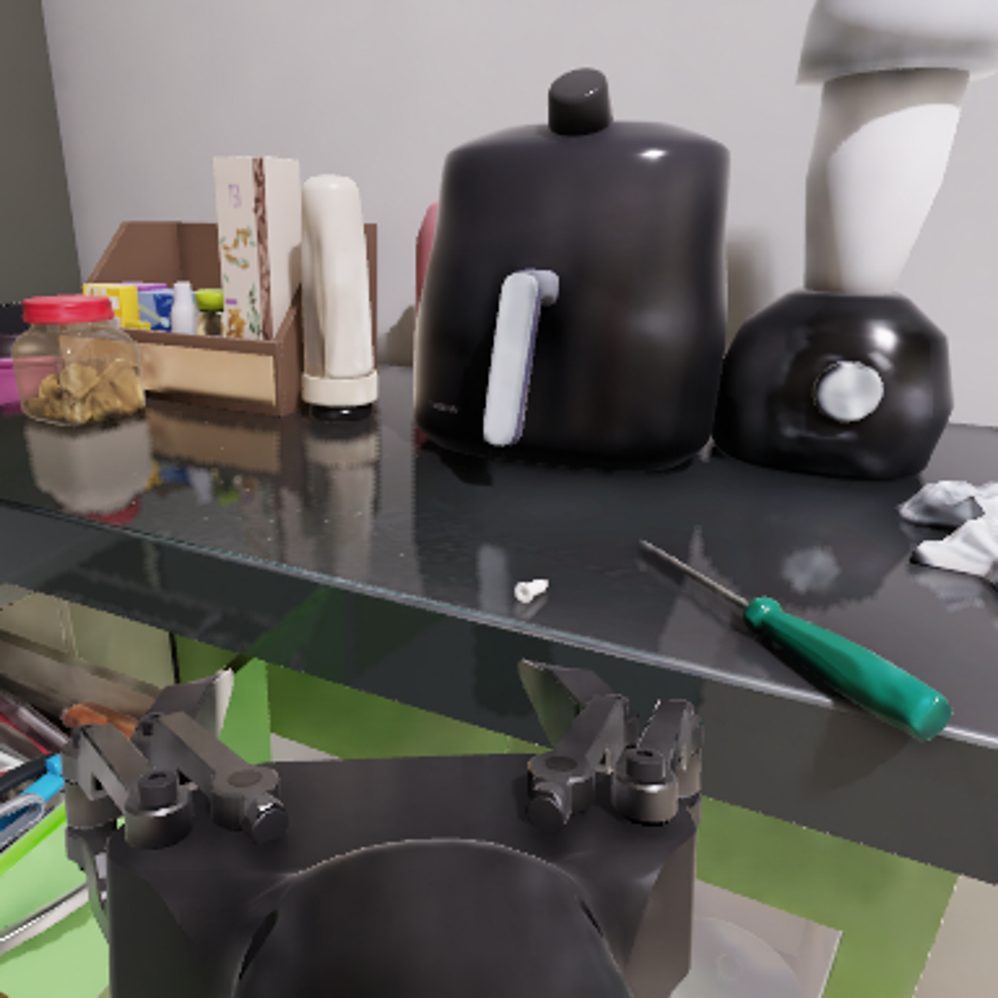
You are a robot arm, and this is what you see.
> I'm curious how wide the cream cylinder is. (Unit: centimeters)
6.8
> I'm curious how wide the air fryer is. (Unit: centimeters)
23.4
> So which is further, the mixer grinder or the tall carton at (271,227)?
tall carton
> Along the viewing direction, how far away is the cream cylinder? (Unit: centimeters)
72.0
